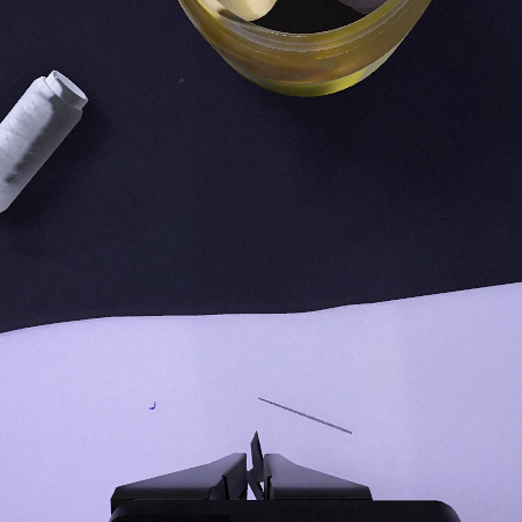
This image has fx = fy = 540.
How far is the white thread spool at (12, 160) from the end effector fingertips? I need it in millimetres. Tell me briefly.
Close to 137 millimeters.
